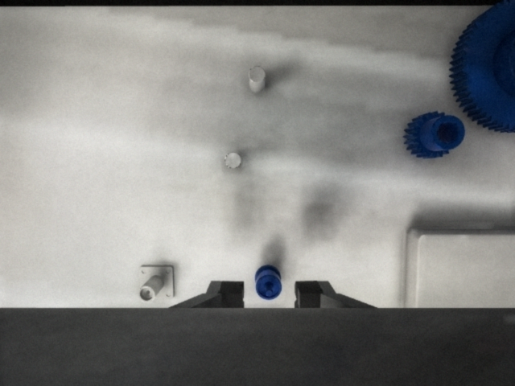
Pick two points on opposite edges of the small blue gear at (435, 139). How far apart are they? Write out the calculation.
Real size ≈ 2.2 cm
Edge pixels: (427, 113), (441, 156)
Size in the image = √((441 − 427)² + (156 − 113)²) = 45 px
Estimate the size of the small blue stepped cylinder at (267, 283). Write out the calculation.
Real size ≈ 1.8 cm
Edge pixels: (266, 264), (269, 299)
Size in the image = √((269 − 266)² + (299 − 264)²) = 35 px
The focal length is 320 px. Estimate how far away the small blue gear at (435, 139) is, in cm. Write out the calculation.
Distance = focal length × real size / size in the image = 320 × 2.2 / 45 = 15.6 cm
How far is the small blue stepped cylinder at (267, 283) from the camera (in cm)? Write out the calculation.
Distance = focal length × real size / size in the image = 320 × 1.8 / 35 = 16.5 cm
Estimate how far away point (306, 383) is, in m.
0.060
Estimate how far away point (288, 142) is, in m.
0.163
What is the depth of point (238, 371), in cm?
6.4
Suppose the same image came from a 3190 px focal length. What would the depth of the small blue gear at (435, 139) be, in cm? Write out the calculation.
Distance = focal length × real size / size in the image = 3190 × 2.2 / 45 = 156.0 cm
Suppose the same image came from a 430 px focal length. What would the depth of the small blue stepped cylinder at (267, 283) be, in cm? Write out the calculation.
Distance = focal length × real size / size in the image = 430 × 1.8 / 35 = 22.1 cm
